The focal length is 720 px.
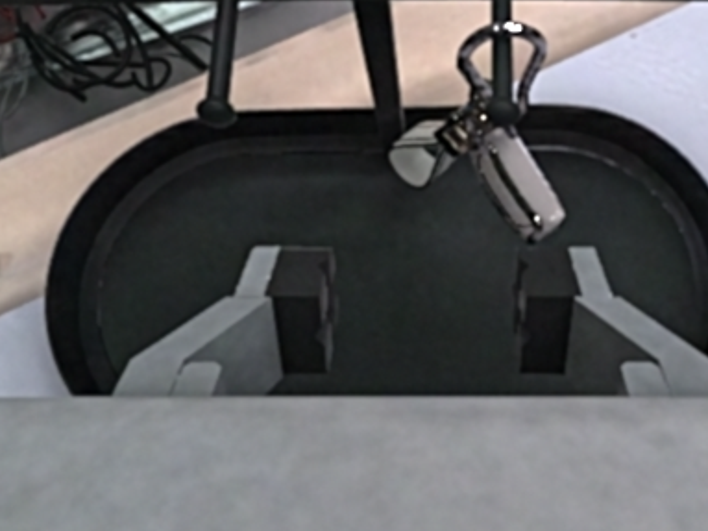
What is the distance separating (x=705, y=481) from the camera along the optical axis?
3.01 inches

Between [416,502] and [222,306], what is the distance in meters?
0.055

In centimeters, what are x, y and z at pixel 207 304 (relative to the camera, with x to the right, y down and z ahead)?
(-6.4, 1.6, 34.5)

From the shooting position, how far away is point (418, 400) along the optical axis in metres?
0.091

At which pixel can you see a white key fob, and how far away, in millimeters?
(492, 161), 212 millimeters

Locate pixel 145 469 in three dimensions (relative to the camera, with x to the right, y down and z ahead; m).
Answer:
(-0.022, 0.022, 0.085)

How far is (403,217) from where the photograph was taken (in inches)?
13.48

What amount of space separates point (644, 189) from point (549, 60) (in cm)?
9.3

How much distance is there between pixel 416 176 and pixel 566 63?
0.123 m

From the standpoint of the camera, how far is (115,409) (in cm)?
9.4

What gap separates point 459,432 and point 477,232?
25.9 centimetres

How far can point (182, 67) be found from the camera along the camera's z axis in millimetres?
1089

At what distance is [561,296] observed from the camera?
11.9cm

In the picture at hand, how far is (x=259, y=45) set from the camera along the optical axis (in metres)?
1.083

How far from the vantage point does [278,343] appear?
0.130 metres
